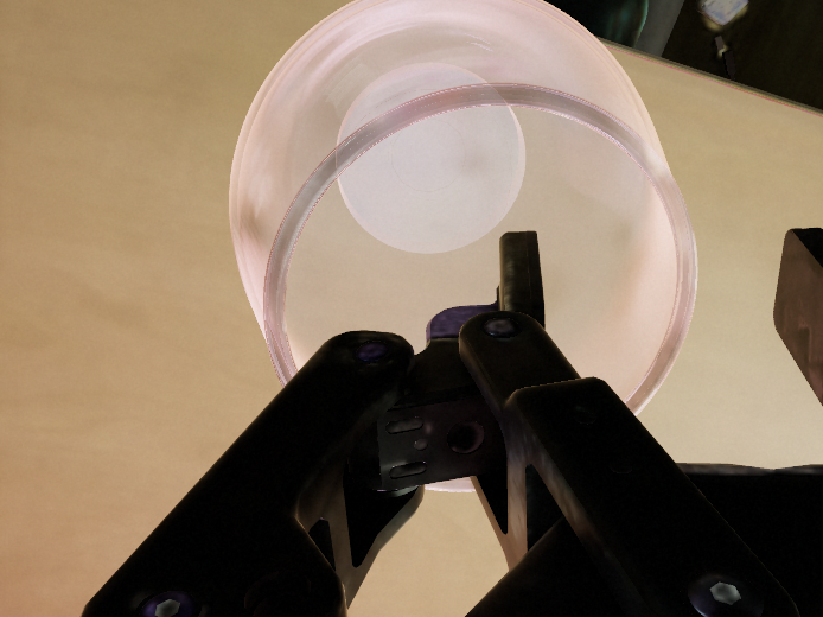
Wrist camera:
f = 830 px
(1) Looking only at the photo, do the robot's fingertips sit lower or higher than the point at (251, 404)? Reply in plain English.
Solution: The robot's fingertips are higher in the photo.
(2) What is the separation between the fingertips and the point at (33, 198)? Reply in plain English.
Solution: About 167 millimeters.
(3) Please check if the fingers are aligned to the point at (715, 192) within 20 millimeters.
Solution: No
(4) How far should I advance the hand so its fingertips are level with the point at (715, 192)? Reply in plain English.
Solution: Around 94 millimeters to go.
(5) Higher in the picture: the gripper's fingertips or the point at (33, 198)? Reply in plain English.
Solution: In the picture, the point at (33, 198) appears higher than the gripper's fingertips.
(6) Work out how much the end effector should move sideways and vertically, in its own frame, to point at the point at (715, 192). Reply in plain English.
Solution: You'd move 35 millimeters to the right and 16 millimeters down.
